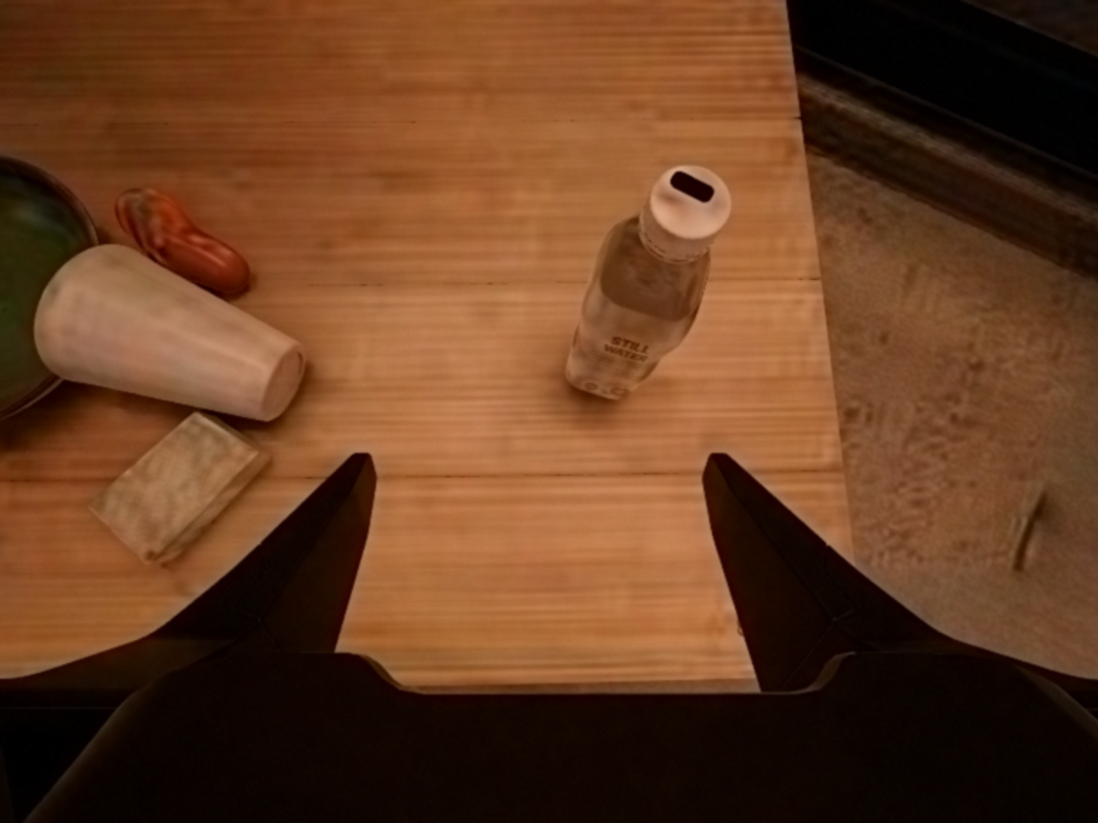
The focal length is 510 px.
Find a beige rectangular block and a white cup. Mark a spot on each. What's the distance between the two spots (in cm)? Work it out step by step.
Beige rectangular block: at (180, 493), depth: about 35.2 cm
White cup: at (248, 367), depth: about 32.9 cm
Difference in the image plane: about 10.3 cm
Depth difference = 35.2 - 32.9 = 2.3 cm
Total distance = sqrt(difference in the image plane^2 + depth difference^2) = sqrt(10.3^2 + 2.3^2) = 10.6 cm
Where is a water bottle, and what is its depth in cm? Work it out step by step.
Pixel: (635, 290)
Edges: (584, 292), (690, 327)
Apparent size = sqrt((690 - 584)^2 + (327 - 292)^2) = 112 px
Real size: about 5.4 cm
Distance = focal length * real size / apparent size = 510 * 5.4 / 112 = 24.6 cm
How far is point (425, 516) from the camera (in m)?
0.375
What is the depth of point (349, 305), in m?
0.406
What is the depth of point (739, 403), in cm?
39.2
